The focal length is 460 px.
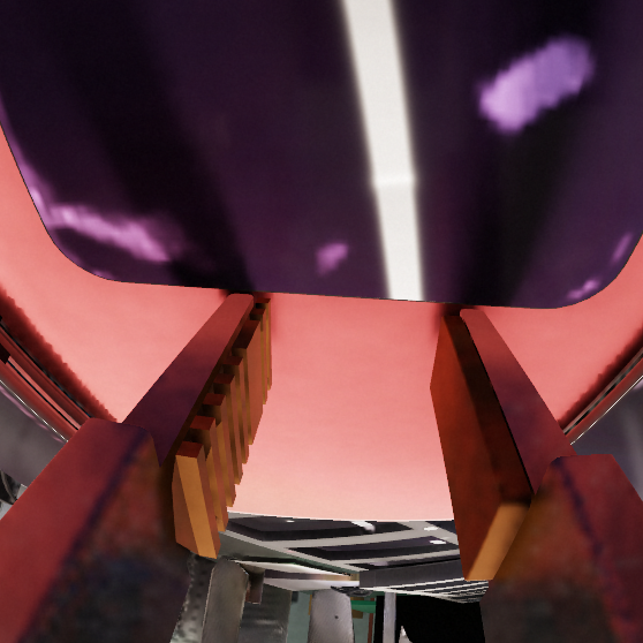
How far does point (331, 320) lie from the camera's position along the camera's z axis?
78mm

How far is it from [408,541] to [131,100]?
0.44 m

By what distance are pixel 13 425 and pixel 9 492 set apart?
211 mm

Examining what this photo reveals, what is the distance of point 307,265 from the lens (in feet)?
0.18

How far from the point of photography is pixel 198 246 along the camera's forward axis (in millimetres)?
55

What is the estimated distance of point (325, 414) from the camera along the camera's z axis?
0.10 meters

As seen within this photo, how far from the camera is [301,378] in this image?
0.09 metres

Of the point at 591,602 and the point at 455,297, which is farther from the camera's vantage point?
the point at 455,297

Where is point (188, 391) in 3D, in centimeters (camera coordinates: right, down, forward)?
(-1.4, 0.8, 4.8)

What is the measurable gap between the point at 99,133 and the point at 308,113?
0.076 feet

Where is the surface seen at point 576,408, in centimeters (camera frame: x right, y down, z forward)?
(6.1, 2.2, 9.7)

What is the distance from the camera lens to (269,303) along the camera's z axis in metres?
0.07

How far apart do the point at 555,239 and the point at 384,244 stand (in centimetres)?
2.1

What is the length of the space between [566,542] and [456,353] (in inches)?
1.30

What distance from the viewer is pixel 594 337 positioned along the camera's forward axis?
7.5 centimetres

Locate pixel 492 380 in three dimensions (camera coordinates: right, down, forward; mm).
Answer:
(20, 7, 52)

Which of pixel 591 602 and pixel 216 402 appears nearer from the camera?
pixel 591 602

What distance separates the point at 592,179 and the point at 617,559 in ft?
0.12

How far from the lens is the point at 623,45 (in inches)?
1.16

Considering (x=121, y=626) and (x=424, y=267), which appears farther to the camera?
(x=424, y=267)

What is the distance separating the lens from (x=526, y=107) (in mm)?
36
